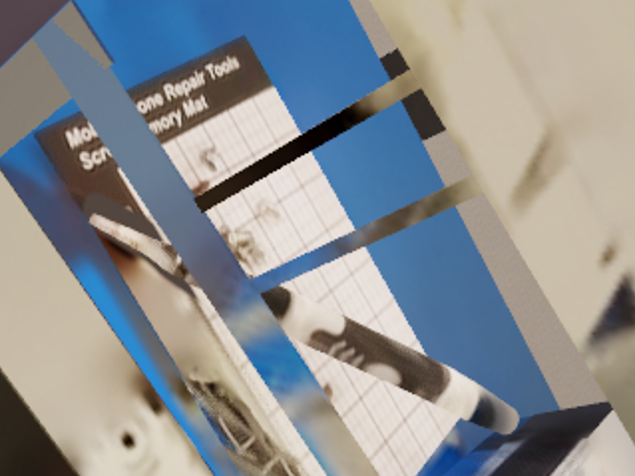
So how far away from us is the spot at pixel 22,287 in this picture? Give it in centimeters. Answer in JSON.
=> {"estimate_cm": 21.6}
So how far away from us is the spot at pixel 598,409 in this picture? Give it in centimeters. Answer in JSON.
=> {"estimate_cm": 31.4}
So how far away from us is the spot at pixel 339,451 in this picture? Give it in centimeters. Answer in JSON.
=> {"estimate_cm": 20.8}
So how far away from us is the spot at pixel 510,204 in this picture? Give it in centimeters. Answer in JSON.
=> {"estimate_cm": 16.0}
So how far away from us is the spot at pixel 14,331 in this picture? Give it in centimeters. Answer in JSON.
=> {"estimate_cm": 21.1}
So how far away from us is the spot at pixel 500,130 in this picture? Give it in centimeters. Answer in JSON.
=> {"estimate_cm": 15.5}
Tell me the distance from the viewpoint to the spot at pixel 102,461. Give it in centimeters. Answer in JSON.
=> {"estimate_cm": 21.5}
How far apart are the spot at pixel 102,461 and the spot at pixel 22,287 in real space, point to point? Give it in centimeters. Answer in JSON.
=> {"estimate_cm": 4.2}
